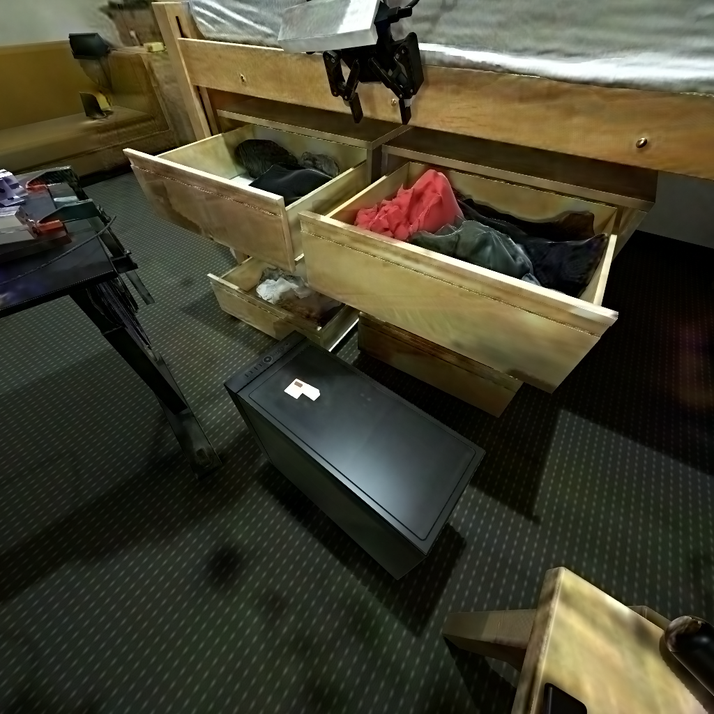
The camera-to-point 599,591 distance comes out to 24 centimetres.
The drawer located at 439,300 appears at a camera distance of 61 centimetres.
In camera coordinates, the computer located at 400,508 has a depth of 55 centimetres.
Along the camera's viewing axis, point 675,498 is 99 centimetres out.
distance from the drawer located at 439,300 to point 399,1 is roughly 59 centimetres
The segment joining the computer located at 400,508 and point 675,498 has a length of 106 centimetres.
